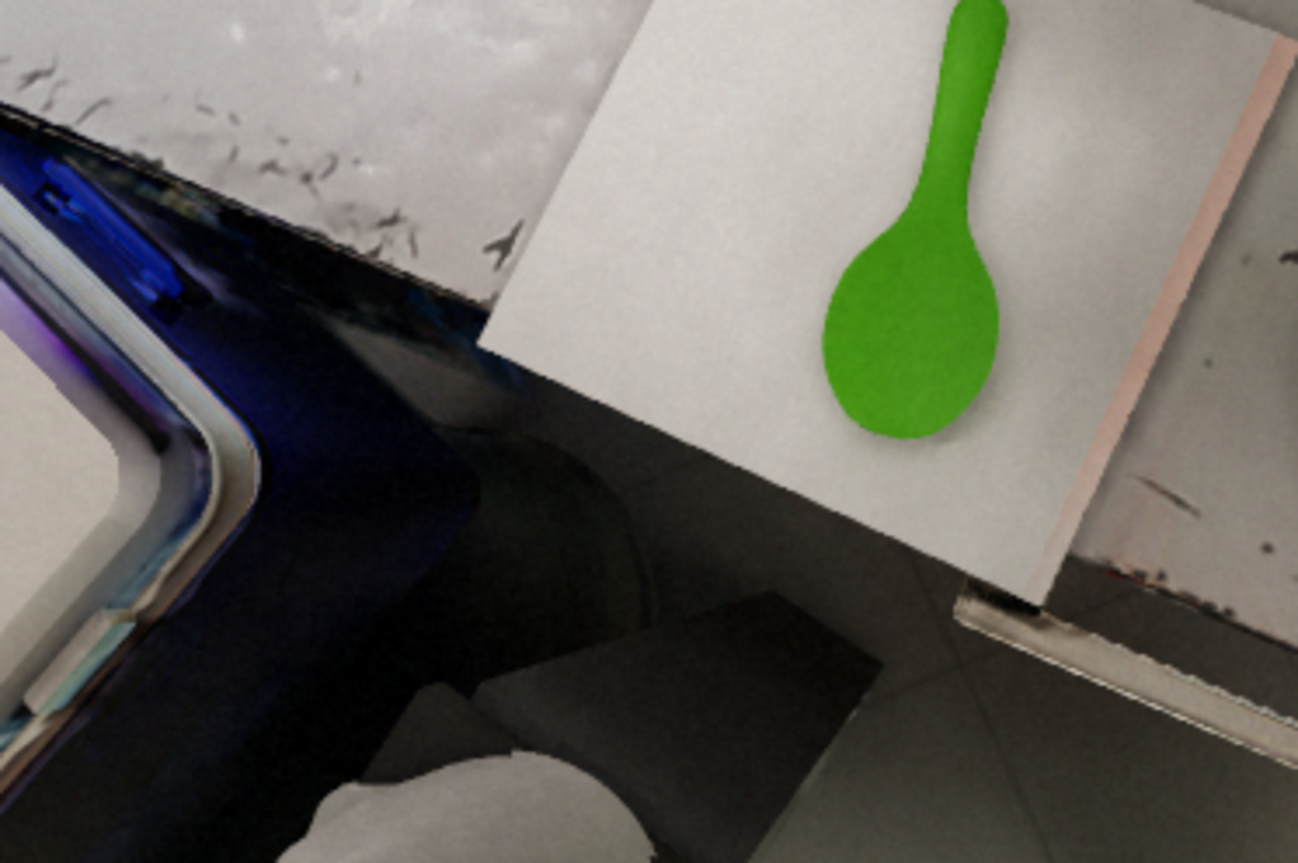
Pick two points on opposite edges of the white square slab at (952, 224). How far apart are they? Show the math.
Real size ≈ 26.8 cm
Edge pixels: (616, 71), (1148, 314)
Size in pixels = √((1148 − 616)² + (314 − 71)²) = 585 px
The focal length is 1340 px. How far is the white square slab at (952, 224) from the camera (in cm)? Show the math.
Depth = focal length × real size / size in pixels = 1340 × 26.8 / 585 = 61.4 cm
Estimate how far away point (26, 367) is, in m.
0.531
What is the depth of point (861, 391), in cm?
58.6
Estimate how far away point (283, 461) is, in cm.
59.7
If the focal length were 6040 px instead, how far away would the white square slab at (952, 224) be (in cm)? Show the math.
Depth = focal length × real size / size in pixels = 6040 × 26.8 / 585 = 276.7 cm
